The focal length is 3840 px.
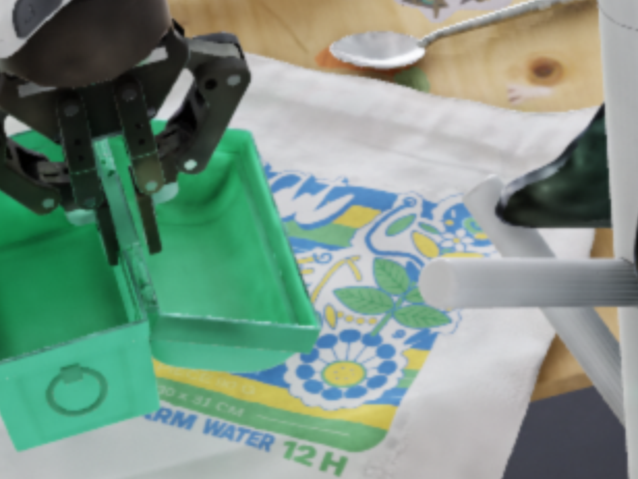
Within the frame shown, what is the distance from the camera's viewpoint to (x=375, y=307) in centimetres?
178.8

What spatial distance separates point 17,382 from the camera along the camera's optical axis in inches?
64.83

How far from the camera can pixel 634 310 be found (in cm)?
137.0

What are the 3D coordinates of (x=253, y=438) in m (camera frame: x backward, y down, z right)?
(-1.739, 0.090, -0.030)

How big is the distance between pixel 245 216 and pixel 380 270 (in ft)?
0.291

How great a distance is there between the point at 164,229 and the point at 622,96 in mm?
489

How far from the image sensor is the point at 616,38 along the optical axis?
50.34 inches

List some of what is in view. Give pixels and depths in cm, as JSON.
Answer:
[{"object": "silver spoon", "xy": [353, 50], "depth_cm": 191.3}]

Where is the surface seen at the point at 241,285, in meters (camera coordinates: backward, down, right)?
(-1.728, 0.020, -0.035)

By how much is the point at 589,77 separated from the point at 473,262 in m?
0.612

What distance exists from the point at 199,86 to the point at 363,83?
267mm

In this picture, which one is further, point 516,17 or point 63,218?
point 516,17

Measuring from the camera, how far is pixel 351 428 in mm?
1733

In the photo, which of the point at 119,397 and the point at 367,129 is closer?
the point at 119,397

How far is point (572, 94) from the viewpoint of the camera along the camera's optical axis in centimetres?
187.9

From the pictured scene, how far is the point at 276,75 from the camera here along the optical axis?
1.902 m

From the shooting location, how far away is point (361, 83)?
6.194ft
